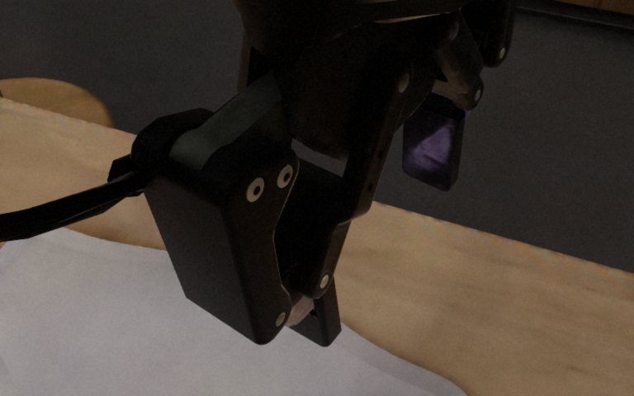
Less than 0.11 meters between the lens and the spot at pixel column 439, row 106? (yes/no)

no

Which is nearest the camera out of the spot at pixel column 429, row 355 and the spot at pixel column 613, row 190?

the spot at pixel column 429, row 355

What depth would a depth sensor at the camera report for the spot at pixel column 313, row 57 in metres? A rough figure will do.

0.13 meters

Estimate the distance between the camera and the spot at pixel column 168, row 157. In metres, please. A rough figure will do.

0.12 meters

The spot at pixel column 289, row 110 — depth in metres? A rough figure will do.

0.14 meters

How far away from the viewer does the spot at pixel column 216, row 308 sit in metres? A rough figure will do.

0.16 meters

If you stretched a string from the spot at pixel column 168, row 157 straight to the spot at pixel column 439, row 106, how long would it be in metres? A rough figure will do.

0.12 meters

